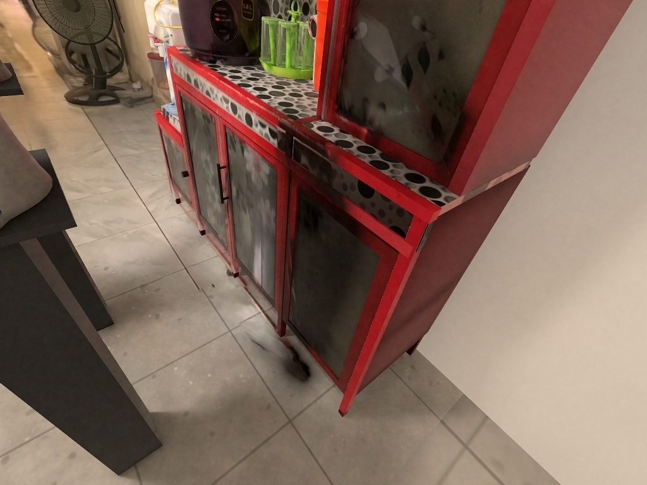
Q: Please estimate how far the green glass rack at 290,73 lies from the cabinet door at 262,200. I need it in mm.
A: 383 mm
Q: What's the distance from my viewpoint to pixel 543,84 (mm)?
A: 461 mm
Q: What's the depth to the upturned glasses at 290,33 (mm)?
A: 842 mm
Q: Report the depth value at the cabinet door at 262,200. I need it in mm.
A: 899 mm
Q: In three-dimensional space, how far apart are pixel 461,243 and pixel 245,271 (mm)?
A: 833 mm
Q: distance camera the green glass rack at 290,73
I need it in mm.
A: 906 mm
